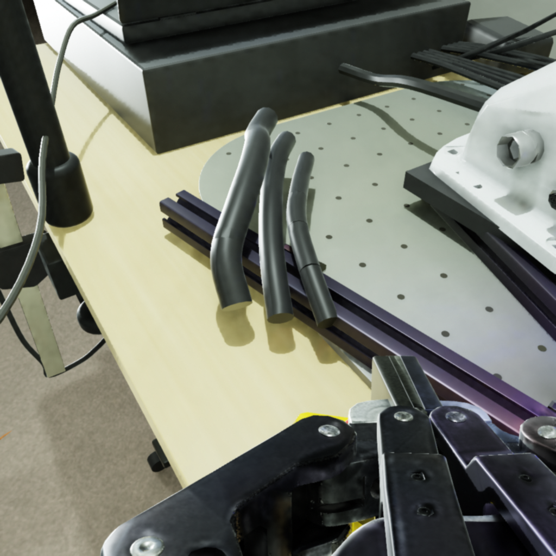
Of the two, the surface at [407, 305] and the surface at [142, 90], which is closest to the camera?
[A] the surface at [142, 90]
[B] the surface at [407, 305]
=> B
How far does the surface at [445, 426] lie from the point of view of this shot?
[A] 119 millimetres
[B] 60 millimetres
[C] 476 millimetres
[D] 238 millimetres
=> A
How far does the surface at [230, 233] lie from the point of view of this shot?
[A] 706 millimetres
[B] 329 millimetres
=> B
